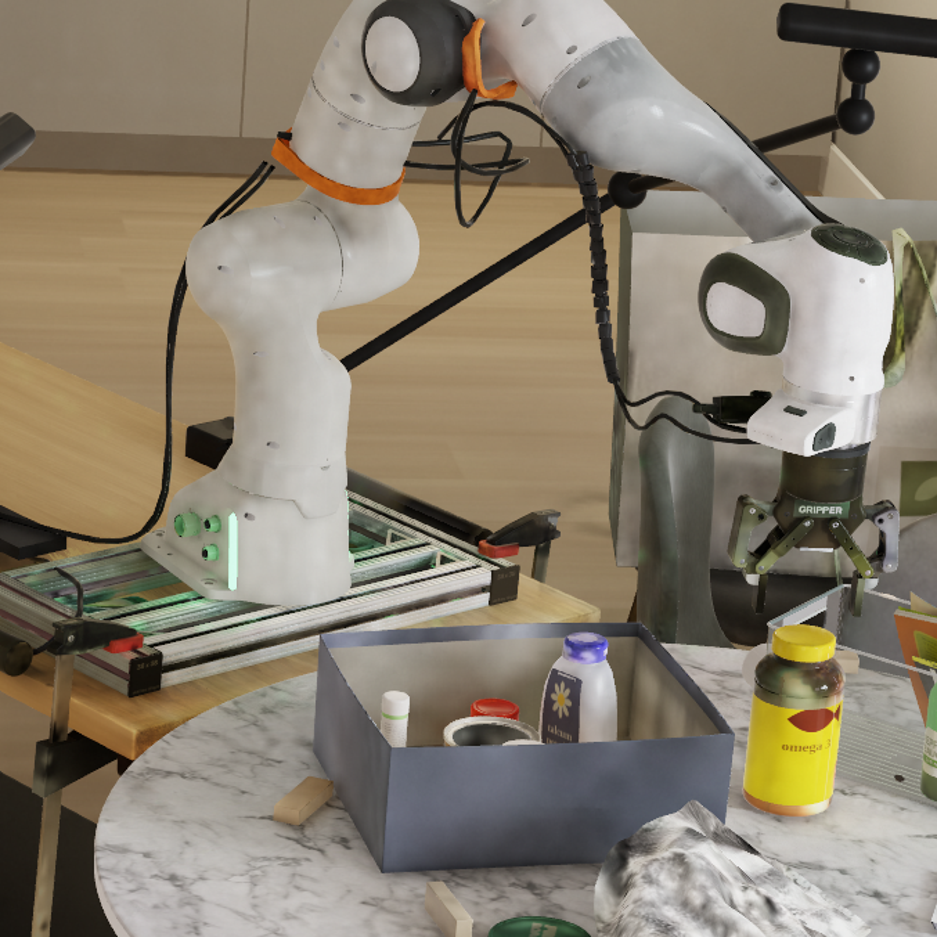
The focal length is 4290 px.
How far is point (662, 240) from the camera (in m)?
5.046
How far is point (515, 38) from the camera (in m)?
3.814
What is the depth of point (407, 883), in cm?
362.2
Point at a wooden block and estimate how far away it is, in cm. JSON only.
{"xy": [309, 797], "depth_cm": 373.5}
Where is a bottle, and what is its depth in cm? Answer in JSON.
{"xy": [800, 735], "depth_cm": 380.0}
